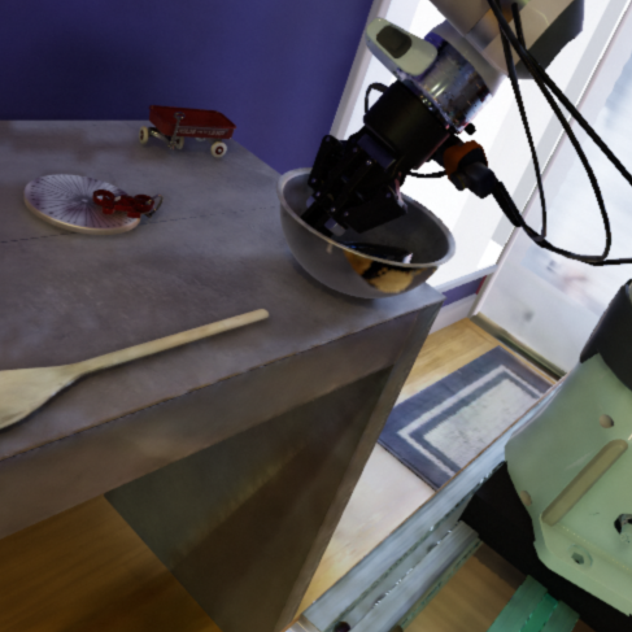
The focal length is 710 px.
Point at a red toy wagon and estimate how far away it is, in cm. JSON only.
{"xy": [166, 126], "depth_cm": 82.9}
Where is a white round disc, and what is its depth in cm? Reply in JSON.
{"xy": [64, 197], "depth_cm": 68.1}
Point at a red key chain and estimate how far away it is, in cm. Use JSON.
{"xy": [139, 208], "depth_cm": 70.4}
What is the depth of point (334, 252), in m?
0.67
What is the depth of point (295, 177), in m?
0.76
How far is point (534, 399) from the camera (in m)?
2.19
